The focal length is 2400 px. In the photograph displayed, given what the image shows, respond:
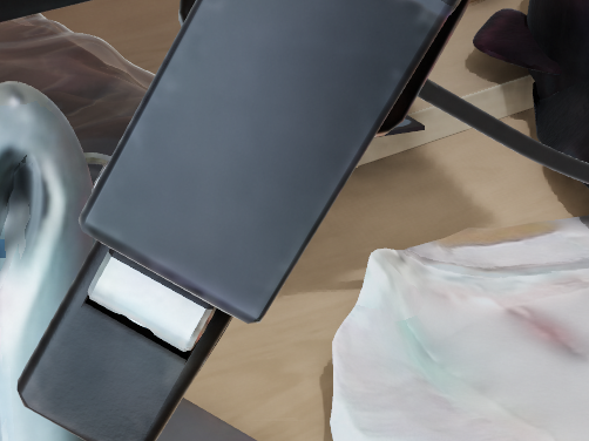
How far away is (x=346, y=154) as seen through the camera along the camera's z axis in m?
0.293

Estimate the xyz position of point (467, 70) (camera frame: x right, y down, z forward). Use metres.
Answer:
(0.071, -0.061, 0.980)

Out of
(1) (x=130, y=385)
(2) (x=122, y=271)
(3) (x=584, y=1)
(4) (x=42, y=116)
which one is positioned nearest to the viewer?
(2) (x=122, y=271)

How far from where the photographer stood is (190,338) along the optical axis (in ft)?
1.074

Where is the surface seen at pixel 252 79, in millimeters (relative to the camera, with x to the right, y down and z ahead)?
(-5, -17, 291)

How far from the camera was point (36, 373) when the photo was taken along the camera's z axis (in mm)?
349

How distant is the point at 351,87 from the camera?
0.289m

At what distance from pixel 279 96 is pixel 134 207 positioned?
0.085 feet

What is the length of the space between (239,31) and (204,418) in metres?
0.462

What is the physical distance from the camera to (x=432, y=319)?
0.803 meters

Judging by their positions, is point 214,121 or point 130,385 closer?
point 214,121

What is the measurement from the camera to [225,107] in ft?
0.964

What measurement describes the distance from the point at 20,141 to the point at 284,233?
3.49 inches

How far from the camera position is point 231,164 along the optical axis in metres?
0.297

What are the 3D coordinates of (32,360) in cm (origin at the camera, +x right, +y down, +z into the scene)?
(-3.8, 2.0, 35.0)

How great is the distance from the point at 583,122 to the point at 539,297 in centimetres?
10.3

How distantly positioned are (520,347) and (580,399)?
3.7 cm

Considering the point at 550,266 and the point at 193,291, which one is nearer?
the point at 193,291

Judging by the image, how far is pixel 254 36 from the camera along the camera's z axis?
0.288 meters

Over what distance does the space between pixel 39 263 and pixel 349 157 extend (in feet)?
0.340

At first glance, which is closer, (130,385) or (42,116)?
(130,385)

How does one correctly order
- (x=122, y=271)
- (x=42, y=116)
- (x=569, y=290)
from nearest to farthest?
1. (x=122, y=271)
2. (x=42, y=116)
3. (x=569, y=290)

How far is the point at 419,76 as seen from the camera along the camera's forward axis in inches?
12.92
